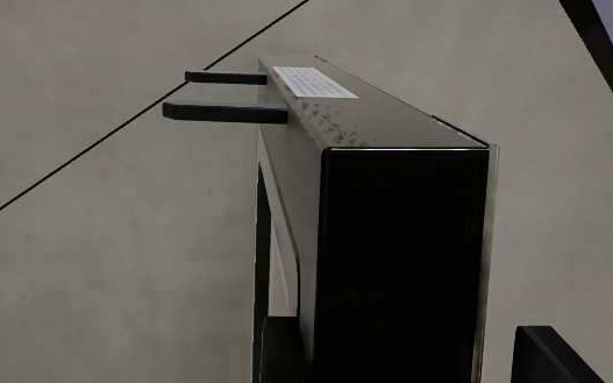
The scene depth at the spot at (492,156) is 0.135 meters.
Between the spot at (137,15) and the spot at (240,290), the distance is 0.160 meters.
The straight-line distance between the spot at (116,380) and the spot at (492,156) is 0.368 meters.
The distance separating the spot at (449,70) and the spot at (71,171) is roughly 0.210 meters.
